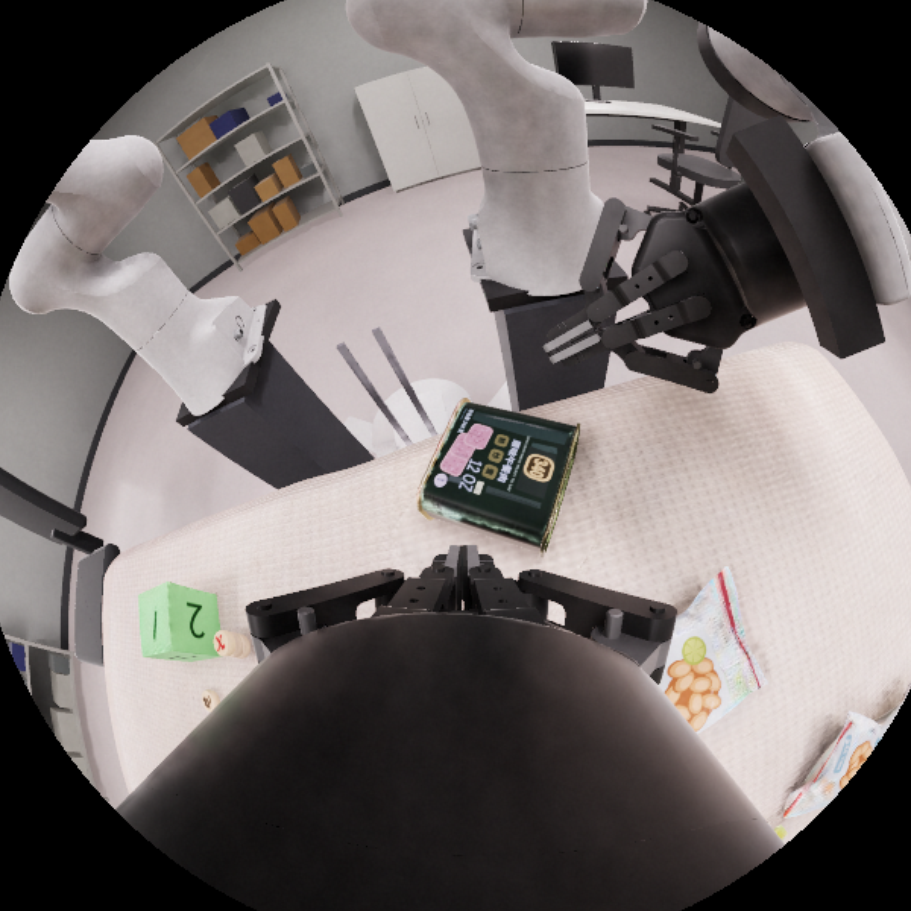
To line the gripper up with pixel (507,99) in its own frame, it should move 3.4cm right and 34.1cm up.
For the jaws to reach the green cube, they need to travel 25.8cm left, 10.2cm down and 4.5cm forward.
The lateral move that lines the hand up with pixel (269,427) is 29.8cm left.
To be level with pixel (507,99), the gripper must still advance 0.9cm.
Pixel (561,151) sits 33.4cm from the gripper's fingertips.
